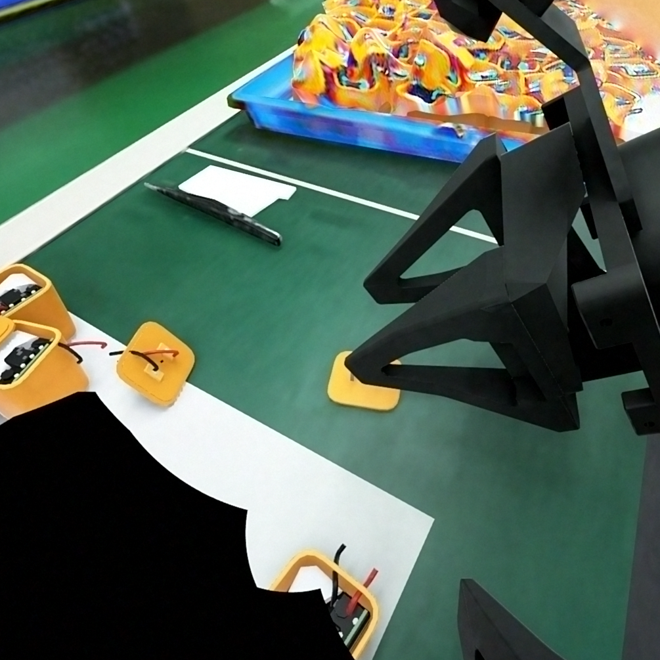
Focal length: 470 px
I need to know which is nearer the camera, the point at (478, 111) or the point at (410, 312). the point at (410, 312)
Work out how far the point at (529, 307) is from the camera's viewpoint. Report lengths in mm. 115 millimetres
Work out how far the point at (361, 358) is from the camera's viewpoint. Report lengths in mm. 173 millimetres
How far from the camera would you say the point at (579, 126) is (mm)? 142 millimetres
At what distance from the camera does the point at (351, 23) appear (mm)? 434 millimetres
